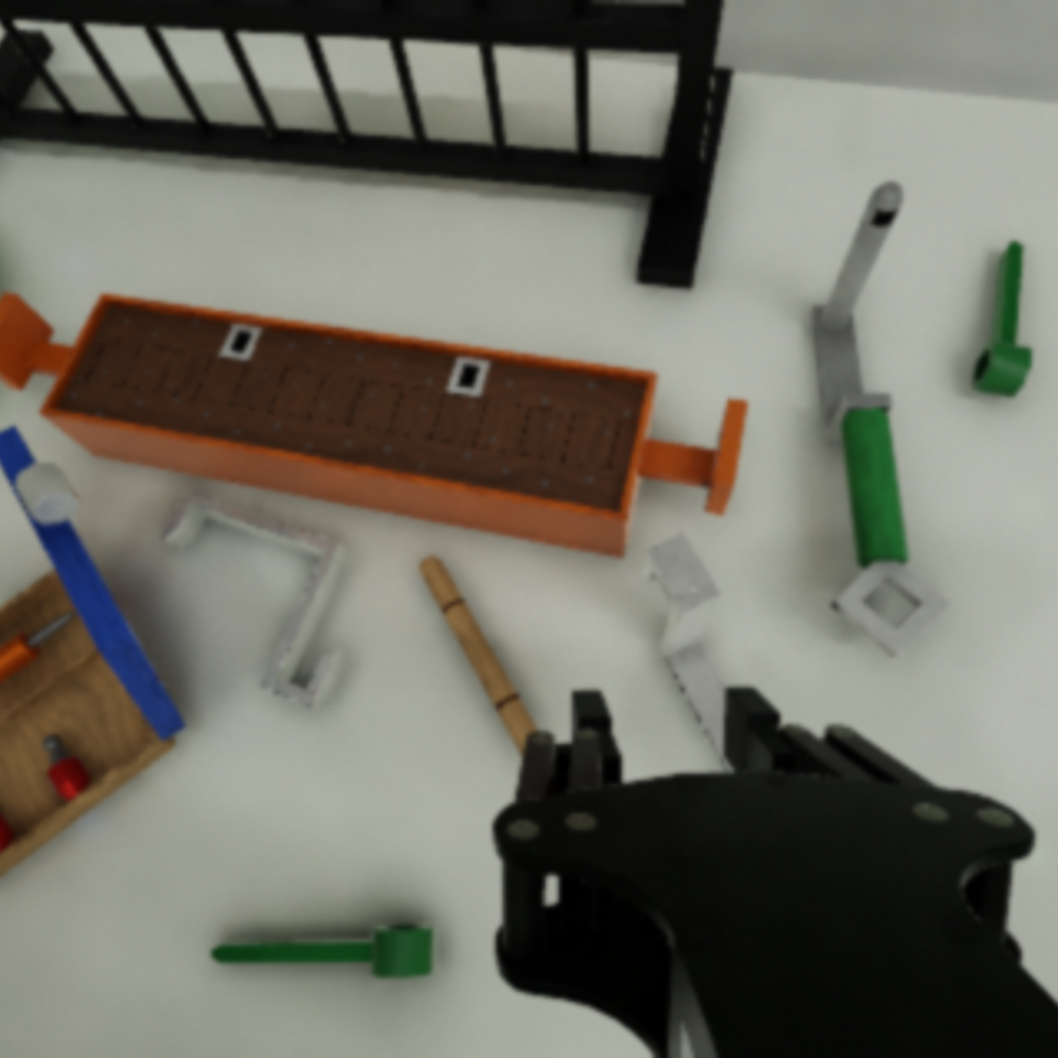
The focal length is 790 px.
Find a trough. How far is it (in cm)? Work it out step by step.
Position in the image: (454, 401)
Endpoints: (339, 501), (365, 331)
Apparent span = √((365 - 339)² + (501 - 331)²) = 172 px
Actual span ≈ 7.3 cm
Distance from the camera = focal length × actual span / apparent span = 790 × 7.3 / 172 = 33.5 cm
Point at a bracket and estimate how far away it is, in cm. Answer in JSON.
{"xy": [695, 590], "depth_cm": 24.6}
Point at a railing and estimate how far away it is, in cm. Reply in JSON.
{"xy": [692, 120], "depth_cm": 32.9}
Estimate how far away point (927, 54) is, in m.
0.381
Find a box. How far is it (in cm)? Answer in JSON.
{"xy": [8, 725], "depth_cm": 32.4}
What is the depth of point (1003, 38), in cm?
36.4
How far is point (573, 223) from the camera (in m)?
0.391
